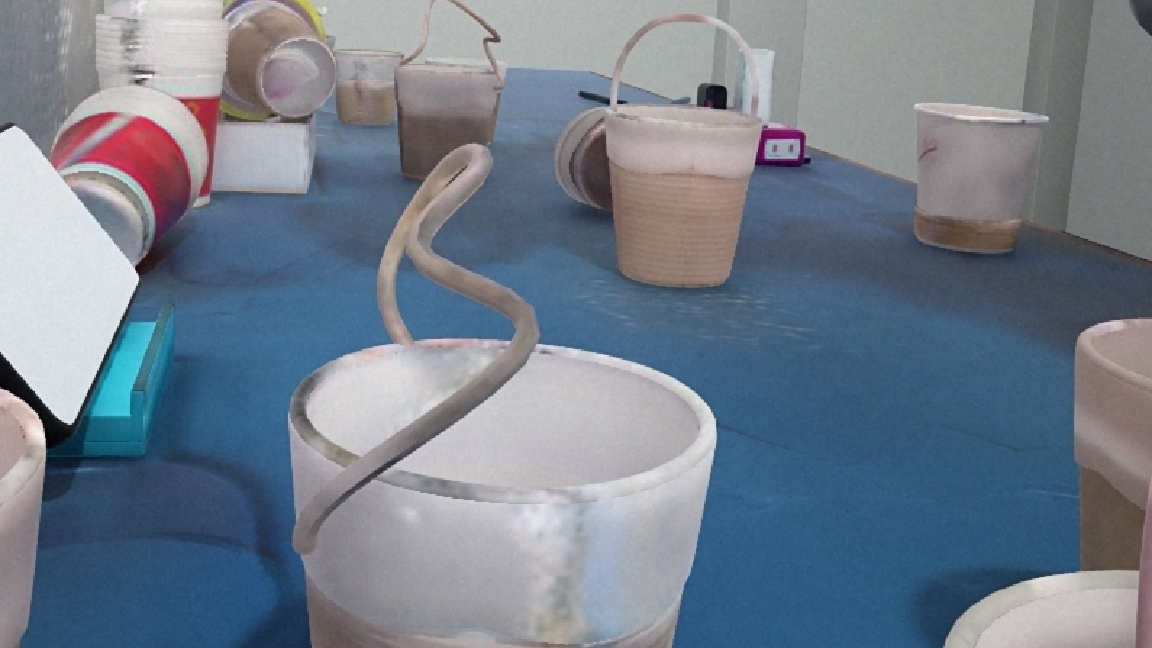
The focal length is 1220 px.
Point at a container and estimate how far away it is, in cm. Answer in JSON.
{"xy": [481, 534], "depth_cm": 16.3}
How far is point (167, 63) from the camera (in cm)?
66.0
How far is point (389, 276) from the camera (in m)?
0.218
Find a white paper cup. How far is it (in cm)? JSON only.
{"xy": [961, 213], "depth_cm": 66.1}
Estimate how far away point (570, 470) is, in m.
0.225
